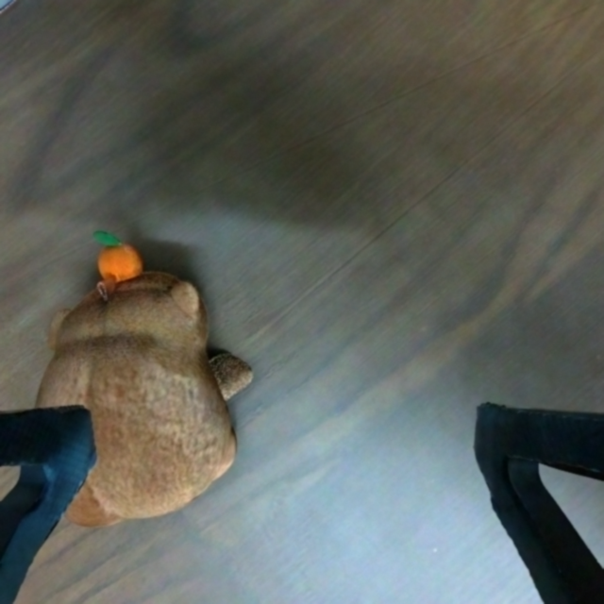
With the brown plush toy at (139, 399) set to zero depth, the point at (489, 300) sits at 72 millimeters.
The point at (336, 599) has a depth from the camera of 206 millimeters.
From the camera's viewpoint, the closer of the point at (527, 491) and the point at (449, 98) is the point at (527, 491).
The distance of the point at (336, 599) from the point at (489, 300) is about 189 millimeters.
The depth at the point at (252, 422) is 213 millimeters.
